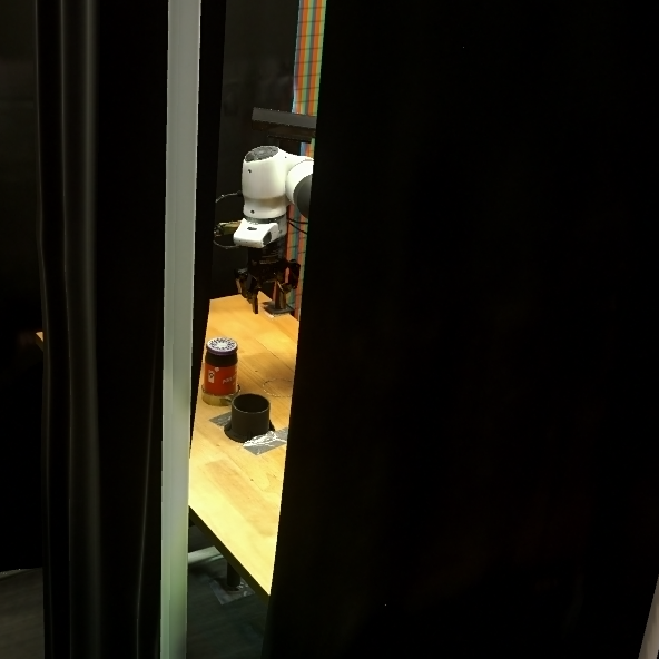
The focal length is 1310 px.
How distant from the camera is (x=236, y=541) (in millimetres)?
2374

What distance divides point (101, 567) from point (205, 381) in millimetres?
717

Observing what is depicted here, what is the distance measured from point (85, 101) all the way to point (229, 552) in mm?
867

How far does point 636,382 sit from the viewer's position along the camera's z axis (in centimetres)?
227.4

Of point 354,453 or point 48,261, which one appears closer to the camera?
point 354,453

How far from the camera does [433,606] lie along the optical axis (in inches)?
87.27

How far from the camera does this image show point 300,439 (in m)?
1.800

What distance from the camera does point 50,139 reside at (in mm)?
2122

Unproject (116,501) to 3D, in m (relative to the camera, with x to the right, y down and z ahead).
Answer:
(-0.334, 0.269, 2.054)

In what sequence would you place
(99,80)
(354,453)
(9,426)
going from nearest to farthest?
(99,80) → (354,453) → (9,426)

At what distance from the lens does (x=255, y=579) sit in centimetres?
228.1

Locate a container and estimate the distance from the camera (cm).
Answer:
[219,376], 276.4 cm

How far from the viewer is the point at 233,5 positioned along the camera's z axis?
2.980 m

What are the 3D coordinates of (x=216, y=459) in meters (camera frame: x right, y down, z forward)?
(-0.225, 0.258, 2.612)

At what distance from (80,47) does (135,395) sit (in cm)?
51.9

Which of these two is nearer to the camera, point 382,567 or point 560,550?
point 382,567

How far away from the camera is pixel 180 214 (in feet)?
4.935

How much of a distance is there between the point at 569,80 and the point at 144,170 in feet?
2.033
